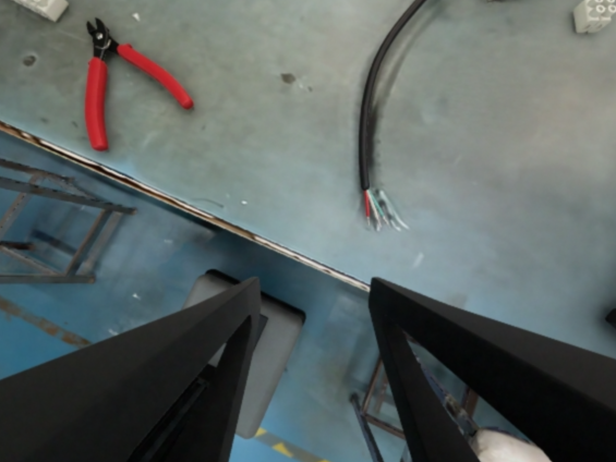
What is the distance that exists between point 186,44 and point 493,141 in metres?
0.31

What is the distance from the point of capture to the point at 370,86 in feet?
0.60

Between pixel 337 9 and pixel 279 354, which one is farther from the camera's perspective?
pixel 279 354

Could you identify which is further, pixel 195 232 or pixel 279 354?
pixel 195 232

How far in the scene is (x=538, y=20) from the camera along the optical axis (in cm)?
20.3

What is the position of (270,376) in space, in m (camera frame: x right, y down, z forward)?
(-0.139, 0.542, 0.757)

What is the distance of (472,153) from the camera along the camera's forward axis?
0.19 metres

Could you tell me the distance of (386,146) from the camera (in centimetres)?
18.8

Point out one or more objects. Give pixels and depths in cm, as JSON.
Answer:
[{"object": "red handled pliers", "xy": [93, 117], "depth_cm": 17.9}, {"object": "black cable", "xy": [364, 138], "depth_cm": 18.0}]

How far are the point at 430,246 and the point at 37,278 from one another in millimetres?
1313

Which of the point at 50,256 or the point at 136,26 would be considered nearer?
the point at 136,26

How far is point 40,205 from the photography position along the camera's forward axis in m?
1.03

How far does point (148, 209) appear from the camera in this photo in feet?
3.37

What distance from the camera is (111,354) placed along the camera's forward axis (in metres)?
0.03

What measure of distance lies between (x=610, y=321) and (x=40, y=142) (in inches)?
20.52

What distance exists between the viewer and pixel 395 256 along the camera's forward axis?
0.18m

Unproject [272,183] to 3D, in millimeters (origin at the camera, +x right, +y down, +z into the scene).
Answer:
(-33, -43, 184)

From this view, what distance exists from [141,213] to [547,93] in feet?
4.48
